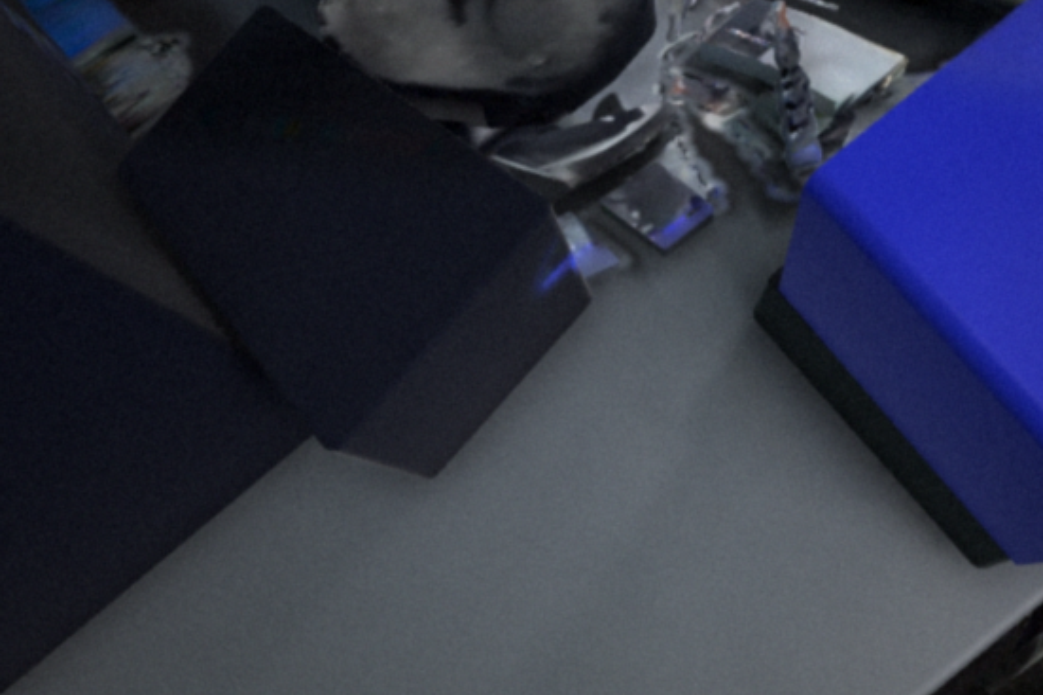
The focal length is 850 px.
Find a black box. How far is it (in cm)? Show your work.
Location: (394, 213)
Edges: (179, 96), (512, 391)
Size in the image = √((512 - 179)² + (391 - 96)²) = 445 px
True size ≈ 10.3 cm
Depth = focal length × true size / size in the image = 850 × 10.3 / 445 = 19.7 cm
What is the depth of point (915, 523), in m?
0.214
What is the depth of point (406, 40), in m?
0.219
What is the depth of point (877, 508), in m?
0.215
